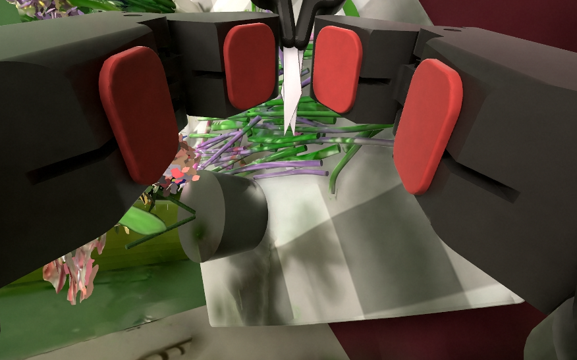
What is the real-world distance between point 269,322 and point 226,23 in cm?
28.9

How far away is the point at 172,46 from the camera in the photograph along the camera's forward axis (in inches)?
4.13

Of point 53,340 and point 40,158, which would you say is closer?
point 40,158

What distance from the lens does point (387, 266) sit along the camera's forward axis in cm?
21.2

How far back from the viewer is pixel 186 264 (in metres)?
0.483

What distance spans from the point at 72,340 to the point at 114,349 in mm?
46

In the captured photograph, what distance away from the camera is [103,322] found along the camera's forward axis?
0.355m

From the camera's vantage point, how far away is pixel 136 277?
420 millimetres

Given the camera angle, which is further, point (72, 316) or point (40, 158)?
point (72, 316)

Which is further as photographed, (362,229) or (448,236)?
(362,229)

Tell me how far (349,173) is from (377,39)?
5.99 inches

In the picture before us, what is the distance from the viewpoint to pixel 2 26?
6.7 cm

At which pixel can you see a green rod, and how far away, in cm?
(327,153), 24.6 cm

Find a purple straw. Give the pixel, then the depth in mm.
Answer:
(387, 142), 199 mm

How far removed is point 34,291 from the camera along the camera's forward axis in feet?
1.122

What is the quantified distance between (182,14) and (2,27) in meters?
0.062

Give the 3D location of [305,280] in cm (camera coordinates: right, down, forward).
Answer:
(1.7, 9.8, 26.7)

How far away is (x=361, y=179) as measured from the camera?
23.2cm

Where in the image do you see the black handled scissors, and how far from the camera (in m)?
(280, 1), 0.127 m

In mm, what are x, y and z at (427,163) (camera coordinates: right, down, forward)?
(35, -4, 66)
